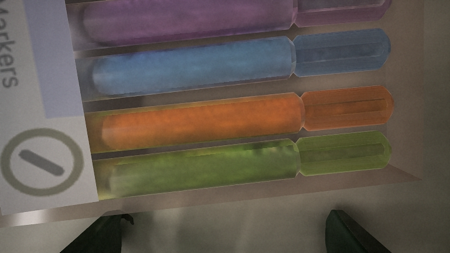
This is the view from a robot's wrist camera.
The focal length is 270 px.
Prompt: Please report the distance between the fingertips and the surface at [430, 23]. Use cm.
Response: approx. 10.1 cm

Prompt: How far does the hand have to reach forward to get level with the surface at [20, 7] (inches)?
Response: approx. 0.6 in

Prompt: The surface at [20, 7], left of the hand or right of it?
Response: left

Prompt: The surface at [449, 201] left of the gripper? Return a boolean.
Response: false

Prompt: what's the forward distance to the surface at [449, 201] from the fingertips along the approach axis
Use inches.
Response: approx. 0.2 in

